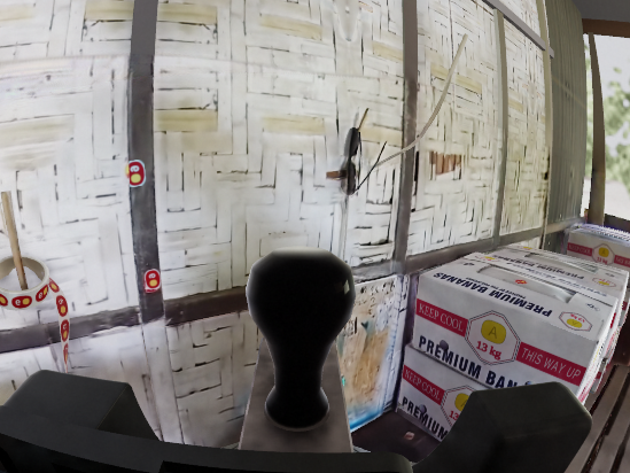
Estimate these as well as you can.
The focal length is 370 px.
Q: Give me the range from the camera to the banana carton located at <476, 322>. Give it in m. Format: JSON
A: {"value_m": 0.838}
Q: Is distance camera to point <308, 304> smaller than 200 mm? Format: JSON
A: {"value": true}
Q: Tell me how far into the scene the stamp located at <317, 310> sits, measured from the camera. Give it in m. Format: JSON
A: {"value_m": 0.101}
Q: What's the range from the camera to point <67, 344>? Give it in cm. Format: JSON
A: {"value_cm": 46.7}
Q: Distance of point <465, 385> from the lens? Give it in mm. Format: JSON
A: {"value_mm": 876}
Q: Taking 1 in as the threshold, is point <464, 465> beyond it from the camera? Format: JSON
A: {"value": true}
